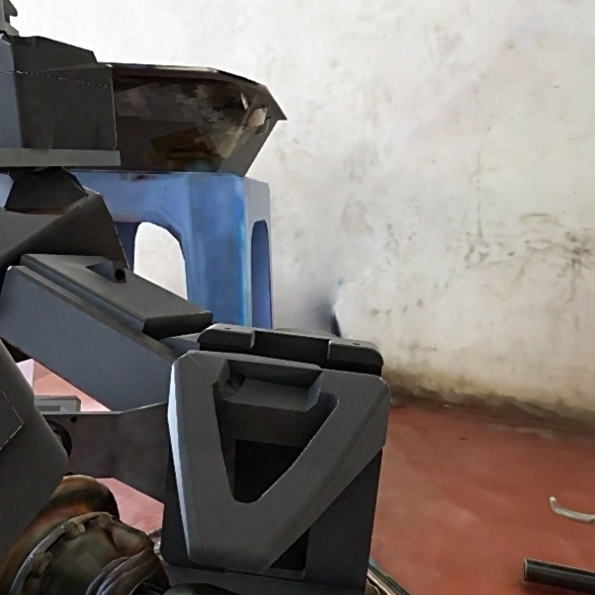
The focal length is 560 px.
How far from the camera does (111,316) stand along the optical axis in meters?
0.30

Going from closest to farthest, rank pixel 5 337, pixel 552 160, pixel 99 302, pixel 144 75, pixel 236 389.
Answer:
1. pixel 236 389
2. pixel 99 302
3. pixel 5 337
4. pixel 144 75
5. pixel 552 160

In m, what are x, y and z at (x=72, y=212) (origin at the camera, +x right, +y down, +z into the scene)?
(-0.142, -0.054, 0.358)

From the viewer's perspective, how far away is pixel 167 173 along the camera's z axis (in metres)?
0.73

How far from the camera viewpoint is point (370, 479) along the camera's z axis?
7.01 inches

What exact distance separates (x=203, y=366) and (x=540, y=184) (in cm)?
90.7

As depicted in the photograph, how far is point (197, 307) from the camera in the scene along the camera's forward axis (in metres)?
0.34

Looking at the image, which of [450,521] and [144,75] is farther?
[450,521]

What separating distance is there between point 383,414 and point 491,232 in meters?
0.89

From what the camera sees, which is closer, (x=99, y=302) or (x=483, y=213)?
(x=99, y=302)

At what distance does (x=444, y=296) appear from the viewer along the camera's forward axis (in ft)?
3.39

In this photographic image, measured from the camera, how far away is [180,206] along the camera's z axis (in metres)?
0.73

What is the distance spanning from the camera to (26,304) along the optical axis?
1.050 feet

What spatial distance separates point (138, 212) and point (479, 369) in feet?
2.16

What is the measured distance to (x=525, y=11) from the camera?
2.975ft

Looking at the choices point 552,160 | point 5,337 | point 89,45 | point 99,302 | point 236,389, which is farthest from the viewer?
point 89,45

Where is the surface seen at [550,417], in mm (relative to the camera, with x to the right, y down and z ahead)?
(445, 210, 980)

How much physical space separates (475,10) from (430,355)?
61.0 cm

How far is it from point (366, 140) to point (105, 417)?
93.1cm

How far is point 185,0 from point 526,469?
1.10m

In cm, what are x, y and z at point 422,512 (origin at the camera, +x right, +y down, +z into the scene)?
(15.7, 26.8, 70.1)

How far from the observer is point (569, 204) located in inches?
36.23

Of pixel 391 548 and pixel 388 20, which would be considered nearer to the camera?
pixel 391 548
